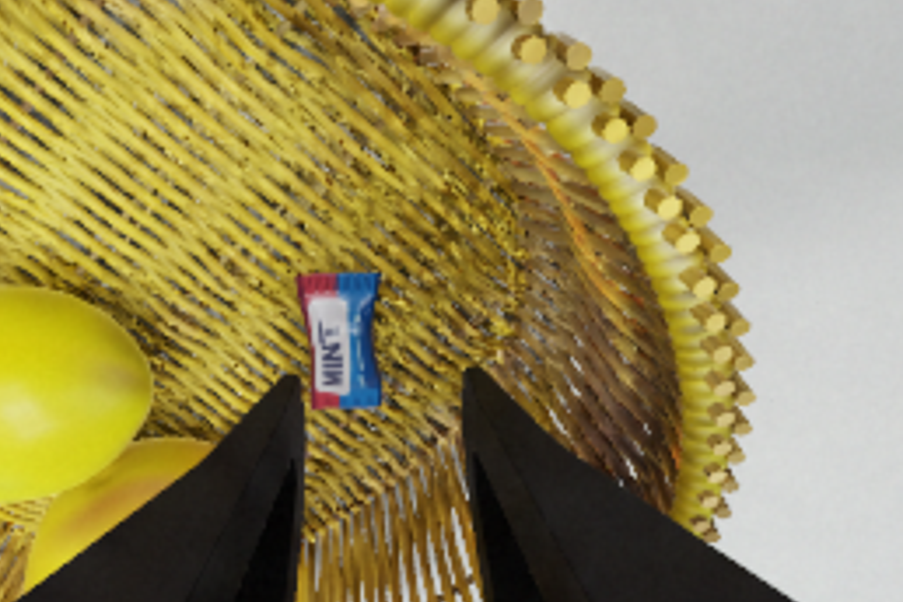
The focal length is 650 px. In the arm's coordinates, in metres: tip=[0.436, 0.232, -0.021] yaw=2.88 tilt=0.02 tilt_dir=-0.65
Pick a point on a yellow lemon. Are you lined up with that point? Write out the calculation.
Yellow lemon: at (8, 376)
Spot straight below the gripper: (382, 220)
Gap right in the image ≈ -0.084 m
Gap up in the image ≈ -0.012 m
Image right, in the arm's axes = (cos(yaw), sin(yaw)) = (cos(2.88), sin(2.88)) = (-0.966, 0.259)
Image up, in the arm's axes = (-sin(yaw), cos(yaw)) = (-0.259, -0.966)
Move = gap right × image right + gap up × image up = -0.084 × (-0.966, 0.259) + (-0.012) × (-0.259, -0.966) = (0.084, -0.010) m
Goal = tip + move = (0.436, 0.232) + (0.084, -0.010) = (0.520, 0.222) m
Distance to move = √(0.084² + (-0.010)²) = 0.085 m
Lined up (within 0.02 m)? 0.085 ≥ 0.02, so no
